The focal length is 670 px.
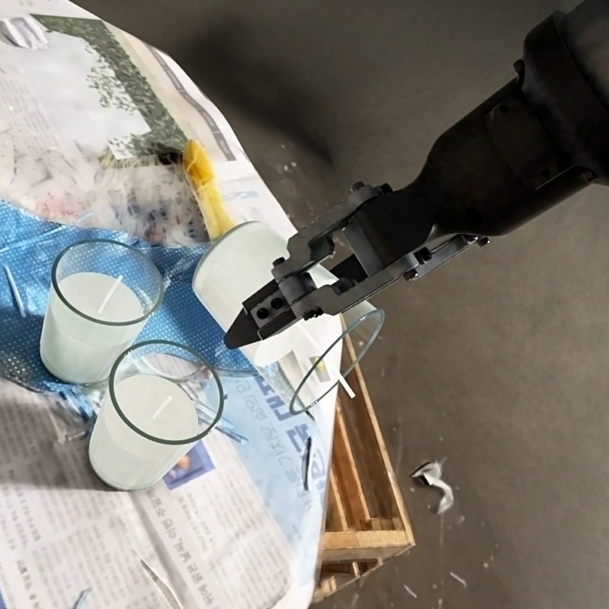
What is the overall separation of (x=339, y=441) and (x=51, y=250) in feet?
2.603

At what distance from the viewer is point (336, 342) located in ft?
1.006

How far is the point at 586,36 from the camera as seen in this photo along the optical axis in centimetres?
21.7

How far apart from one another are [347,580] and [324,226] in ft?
3.255

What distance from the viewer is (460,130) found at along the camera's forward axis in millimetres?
257

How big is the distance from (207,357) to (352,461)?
70.1 cm

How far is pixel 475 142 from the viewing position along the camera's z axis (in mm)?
249

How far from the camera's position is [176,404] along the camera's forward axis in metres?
0.426

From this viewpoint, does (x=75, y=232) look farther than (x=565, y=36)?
Yes

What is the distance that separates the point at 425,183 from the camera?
260 millimetres

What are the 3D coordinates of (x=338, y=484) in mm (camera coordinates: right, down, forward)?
(60, 320, 1197)

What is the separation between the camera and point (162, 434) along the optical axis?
0.409 m

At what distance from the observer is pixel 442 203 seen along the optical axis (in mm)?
258

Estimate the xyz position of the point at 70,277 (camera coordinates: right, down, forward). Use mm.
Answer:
(-155, -18, 441)

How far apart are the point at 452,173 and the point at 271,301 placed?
0.093 metres

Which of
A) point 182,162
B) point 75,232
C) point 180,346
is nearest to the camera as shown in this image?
point 180,346
